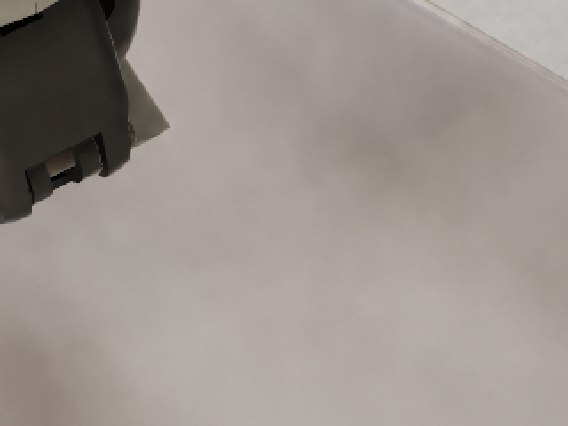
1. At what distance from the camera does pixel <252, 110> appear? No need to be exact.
0.58 m
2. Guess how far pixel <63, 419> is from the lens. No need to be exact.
0.55 m
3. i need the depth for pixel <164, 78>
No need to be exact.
0.58 m
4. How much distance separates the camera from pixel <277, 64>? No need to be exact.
0.58 m
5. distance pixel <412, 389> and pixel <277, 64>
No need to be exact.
0.07 m
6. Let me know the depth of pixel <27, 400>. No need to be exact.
0.55 m
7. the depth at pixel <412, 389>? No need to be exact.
0.56 m
